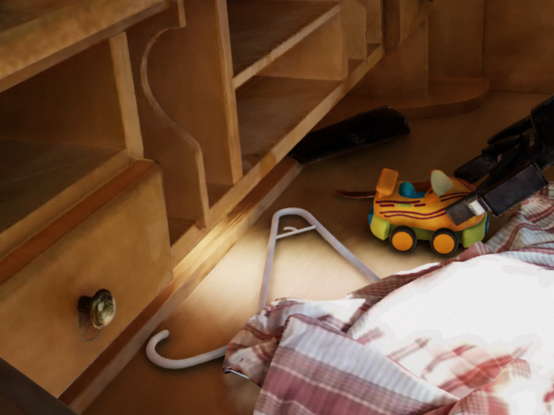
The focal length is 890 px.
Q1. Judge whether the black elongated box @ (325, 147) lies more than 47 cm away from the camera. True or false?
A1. true

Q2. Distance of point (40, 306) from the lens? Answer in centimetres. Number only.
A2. 45.5

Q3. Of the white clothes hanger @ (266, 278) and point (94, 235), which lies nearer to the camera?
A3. point (94, 235)

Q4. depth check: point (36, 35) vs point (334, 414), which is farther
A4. point (334, 414)

